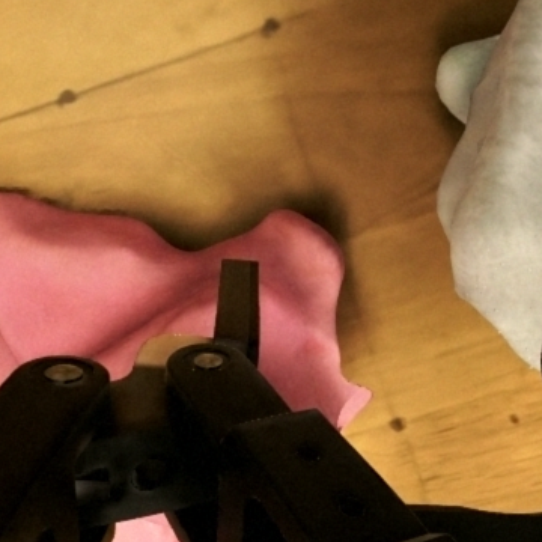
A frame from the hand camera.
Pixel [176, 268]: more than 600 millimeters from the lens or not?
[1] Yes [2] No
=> [2] No
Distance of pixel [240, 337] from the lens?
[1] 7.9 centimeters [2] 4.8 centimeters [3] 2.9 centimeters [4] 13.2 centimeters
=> [4] 13.2 centimeters
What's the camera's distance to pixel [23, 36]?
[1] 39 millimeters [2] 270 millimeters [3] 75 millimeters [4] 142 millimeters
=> [2] 270 millimeters
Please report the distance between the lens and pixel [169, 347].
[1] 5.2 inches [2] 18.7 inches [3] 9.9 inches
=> [1] 5.2 inches
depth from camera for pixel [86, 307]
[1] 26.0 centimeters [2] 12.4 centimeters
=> [1] 26.0 centimeters
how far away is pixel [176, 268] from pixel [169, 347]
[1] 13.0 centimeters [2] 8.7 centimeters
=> [1] 13.0 centimeters
